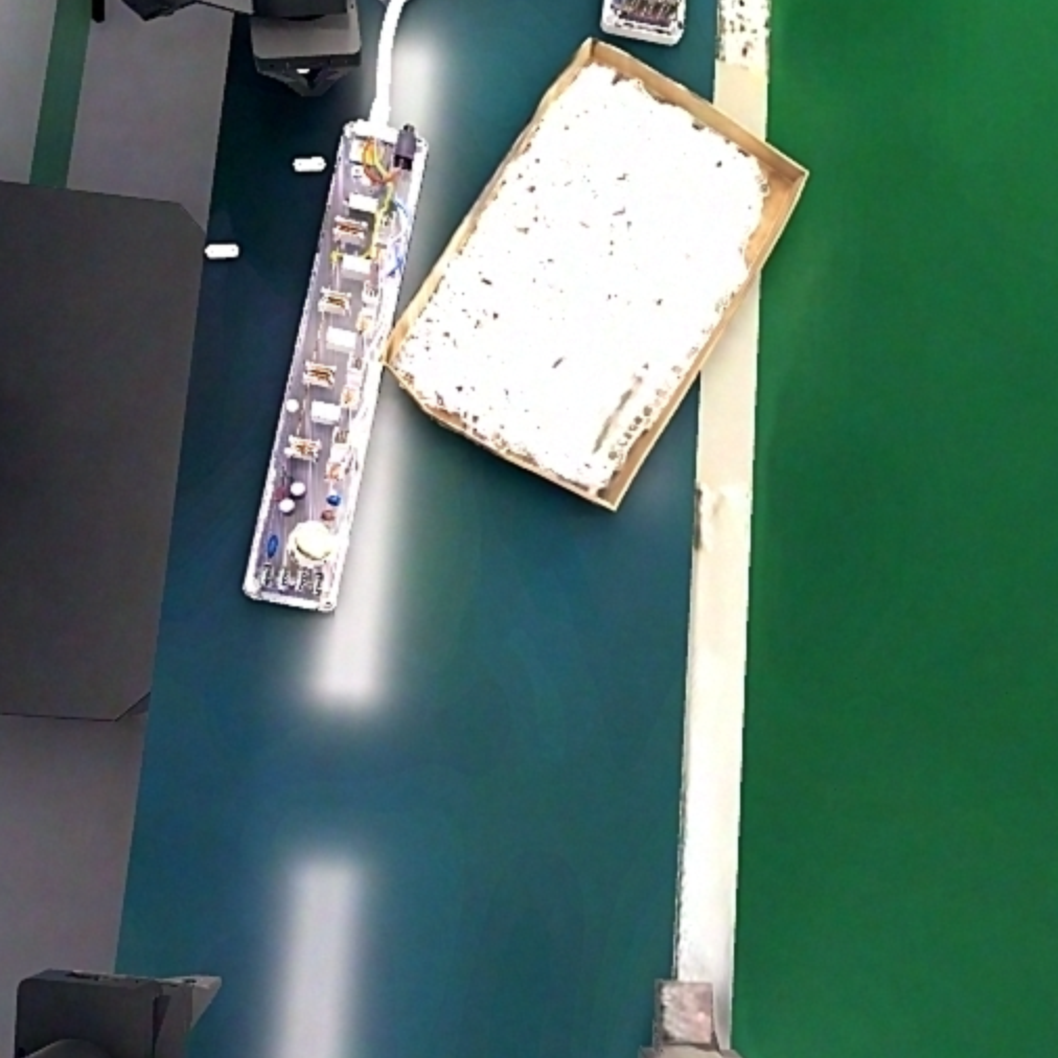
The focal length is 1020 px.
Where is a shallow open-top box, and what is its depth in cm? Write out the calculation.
Location: (751, 145)
Opposite edges: (472, 201), (712, 347)
Size in pixels = sqrt((712 - 472)^2 + (347 - 201)^2) = 281 px
Real size ≈ 19.7 cm
Distance = focal length * real size / size in pixels = 1020 * 19.7 / 281 = 71.5 cm
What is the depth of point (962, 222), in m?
0.798
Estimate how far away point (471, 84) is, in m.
0.752
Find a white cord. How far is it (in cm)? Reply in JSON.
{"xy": [383, 113], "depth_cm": 71.2}
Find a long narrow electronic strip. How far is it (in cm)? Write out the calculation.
Location: (364, 224)
Opposite edges: (287, 604), (385, 127)
Size in pixels = sqrt((385 - 287)^2 + (604 - 127)^2) = 487 px
Real size ≈ 33.6 cm
Distance = focal length * real size / size in pixels = 1020 * 33.6 / 487 = 70.4 cm
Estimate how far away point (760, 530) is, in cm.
74.1
